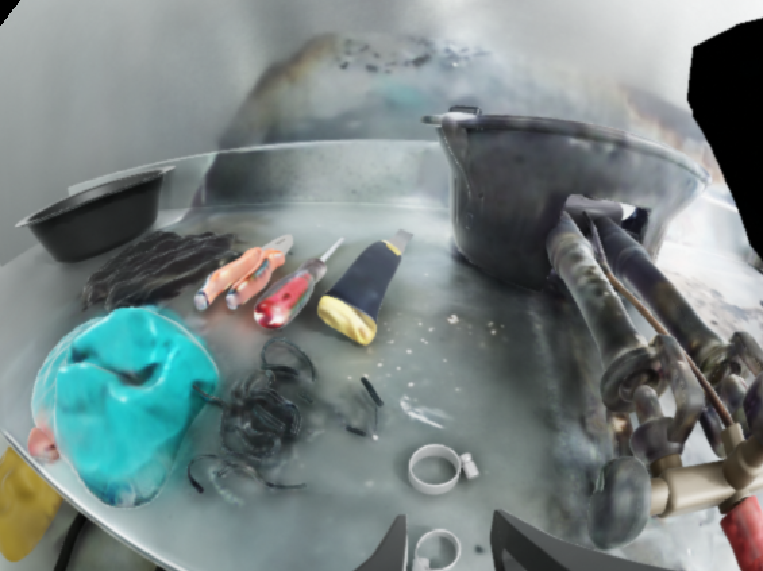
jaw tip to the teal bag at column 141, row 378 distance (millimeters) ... 192
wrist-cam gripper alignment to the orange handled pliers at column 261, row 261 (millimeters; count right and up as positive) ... -154, +102
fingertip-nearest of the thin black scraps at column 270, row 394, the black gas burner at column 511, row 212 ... thin black scraps
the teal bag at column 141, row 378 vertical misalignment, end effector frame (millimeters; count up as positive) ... +24
